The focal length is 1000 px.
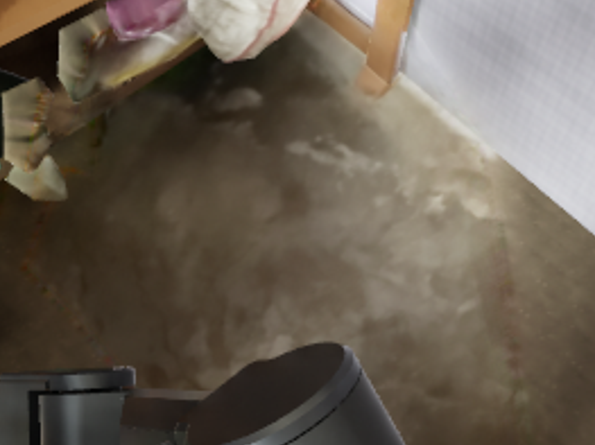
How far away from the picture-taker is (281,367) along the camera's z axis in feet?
2.138

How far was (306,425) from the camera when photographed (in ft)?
1.867

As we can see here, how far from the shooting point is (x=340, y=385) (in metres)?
0.585

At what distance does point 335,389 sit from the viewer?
58.2 cm

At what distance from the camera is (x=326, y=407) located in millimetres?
575

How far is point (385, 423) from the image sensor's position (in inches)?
24.07

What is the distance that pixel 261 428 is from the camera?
0.571 meters
